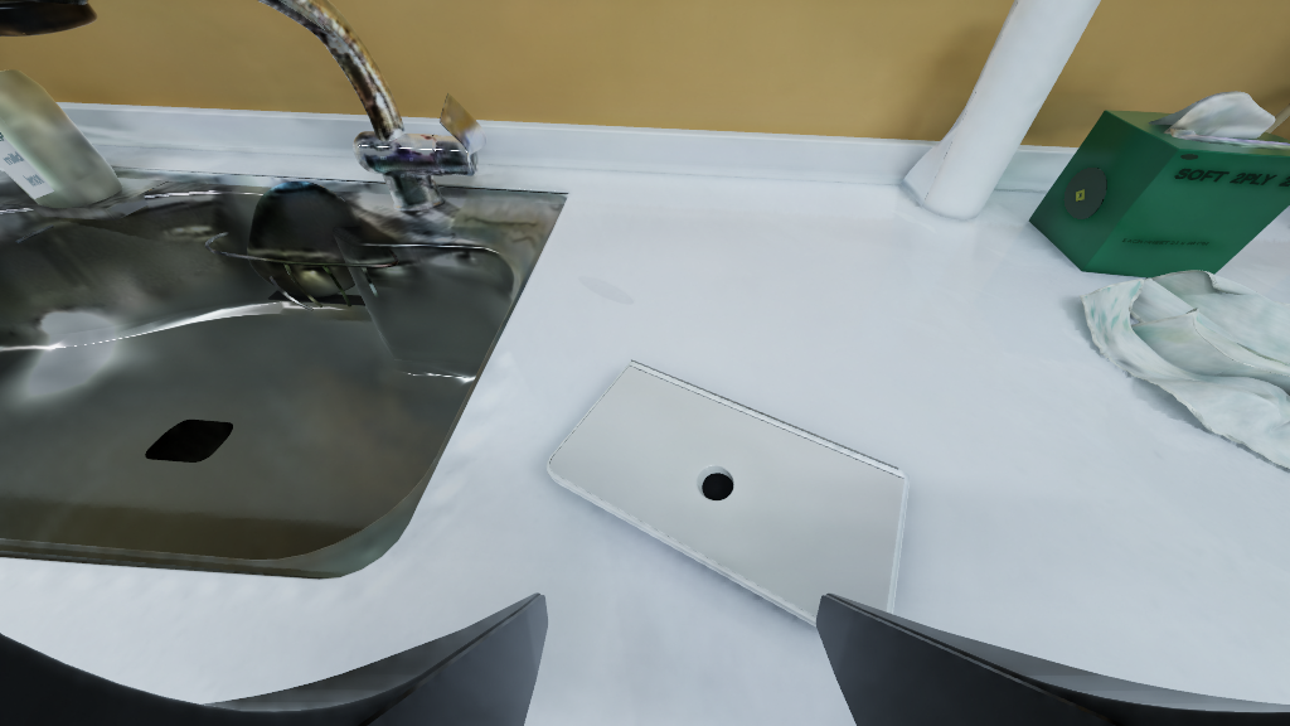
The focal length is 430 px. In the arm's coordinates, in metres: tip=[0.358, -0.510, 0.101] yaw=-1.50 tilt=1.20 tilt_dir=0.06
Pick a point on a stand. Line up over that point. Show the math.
Stand: pixel (665, 479)
Where the gripper would land: (662, 682)
Error right in the image ≈ 0.003 m
Error up in the image ≈ 0.084 m
Image right, in the arm's axes = (cos(yaw), sin(yaw)) = (cos(-1.50), sin(-1.50)) = (0.071, -0.997)
Image up, in the arm's axes = (-sin(yaw), cos(yaw)) = (0.997, 0.071)
Move = error right · image right + error up · image up = 0.003 · (0.071, -0.997) + 0.084 · (0.997, 0.071) = (0.084, 0.003) m
Goal = tip + move = (0.358, -0.510) + (0.084, 0.003) = (0.442, -0.507) m
Distance to move = √(0.084² + 0.003²) = 0.084 m
Lined up before the move (within 0.02 m)? 0.084 ≥ 0.02, so no
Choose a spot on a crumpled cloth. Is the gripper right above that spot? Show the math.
Crumpled cloth: pixel (1225, 359)
Where the gripper would land: (662, 682)
Error right in the image ≈ 0.398 m
Error up in the image ≈ 0.181 m
Image right, in the arm's axes = (cos(yaw), sin(yaw)) = (cos(-1.50), sin(-1.50)) = (0.071, -0.997)
Image up, in the arm's axes = (-sin(yaw), cos(yaw)) = (0.997, 0.071)
Move = error right · image right + error up · image up = 0.398 · (0.071, -0.997) + 0.181 · (0.997, 0.071) = (0.209, -0.384) m
Goal = tip + move = (0.358, -0.510) + (0.209, -0.384) = (0.567, -0.894) m
Distance to move = √(0.209² + (-0.384)²) = 0.437 m
Lined up (within 0.02 m)? 0.437 ≥ 0.02, so no
